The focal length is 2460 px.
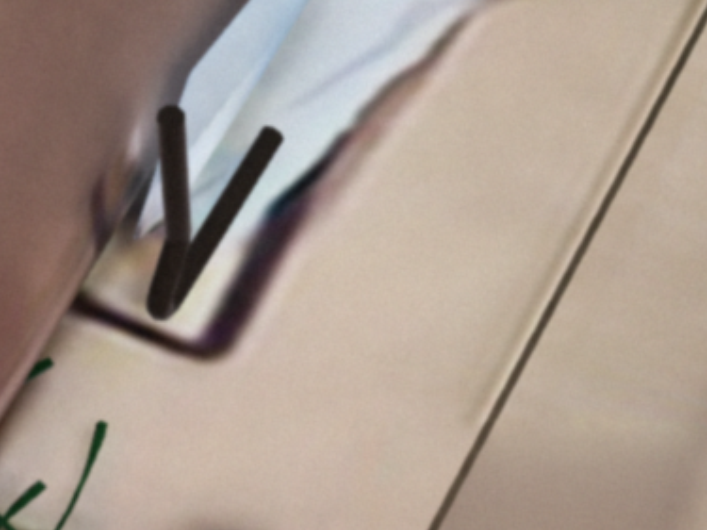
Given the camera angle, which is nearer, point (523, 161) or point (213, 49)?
point (213, 49)

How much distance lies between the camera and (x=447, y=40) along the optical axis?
0.710m

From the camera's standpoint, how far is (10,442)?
0.643 meters

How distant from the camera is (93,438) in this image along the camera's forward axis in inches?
25.23

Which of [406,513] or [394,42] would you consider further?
[394,42]

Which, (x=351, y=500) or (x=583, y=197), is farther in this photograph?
(x=583, y=197)

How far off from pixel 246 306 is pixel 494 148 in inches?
3.39

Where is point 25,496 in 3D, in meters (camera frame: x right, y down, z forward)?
(-0.081, 0.057, 0.605)

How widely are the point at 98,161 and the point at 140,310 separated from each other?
0.059m

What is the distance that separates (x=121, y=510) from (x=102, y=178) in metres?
0.086

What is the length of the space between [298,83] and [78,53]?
0.136 m

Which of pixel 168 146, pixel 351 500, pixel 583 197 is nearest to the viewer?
pixel 168 146

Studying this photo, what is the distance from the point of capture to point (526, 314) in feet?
2.186

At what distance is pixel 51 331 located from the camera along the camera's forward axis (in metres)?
0.634

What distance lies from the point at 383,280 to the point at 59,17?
0.494 feet

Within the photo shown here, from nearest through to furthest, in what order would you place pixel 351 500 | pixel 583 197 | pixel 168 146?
pixel 168 146 < pixel 351 500 < pixel 583 197

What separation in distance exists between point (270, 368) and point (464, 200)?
7.5 cm

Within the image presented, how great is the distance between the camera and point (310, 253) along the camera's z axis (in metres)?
0.674

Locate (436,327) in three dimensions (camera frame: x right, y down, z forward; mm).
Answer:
(22, 17, 664)

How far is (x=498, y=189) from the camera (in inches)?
26.99

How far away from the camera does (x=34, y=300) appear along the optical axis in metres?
0.612

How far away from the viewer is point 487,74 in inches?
27.74

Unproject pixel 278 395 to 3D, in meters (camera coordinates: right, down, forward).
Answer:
(-0.020, 0.034, 0.652)
